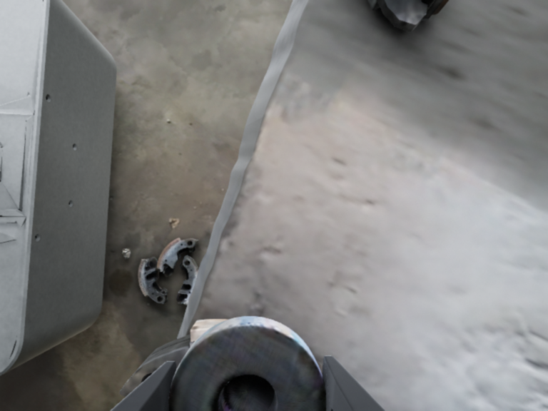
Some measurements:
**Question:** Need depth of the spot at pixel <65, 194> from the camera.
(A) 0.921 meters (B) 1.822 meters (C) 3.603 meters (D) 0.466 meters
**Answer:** (D) 0.466 meters

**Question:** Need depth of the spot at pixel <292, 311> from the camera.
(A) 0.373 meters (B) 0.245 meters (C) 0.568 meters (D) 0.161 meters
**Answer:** (D) 0.161 meters

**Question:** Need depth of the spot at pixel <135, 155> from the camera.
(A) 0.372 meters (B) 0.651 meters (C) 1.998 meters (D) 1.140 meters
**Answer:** (B) 0.651 meters

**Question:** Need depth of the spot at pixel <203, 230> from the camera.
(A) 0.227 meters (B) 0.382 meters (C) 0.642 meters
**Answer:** (C) 0.642 meters

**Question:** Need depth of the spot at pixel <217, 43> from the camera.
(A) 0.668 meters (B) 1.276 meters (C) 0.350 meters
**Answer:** (A) 0.668 meters

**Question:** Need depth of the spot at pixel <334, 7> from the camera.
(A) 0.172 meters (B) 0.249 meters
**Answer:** (A) 0.172 meters

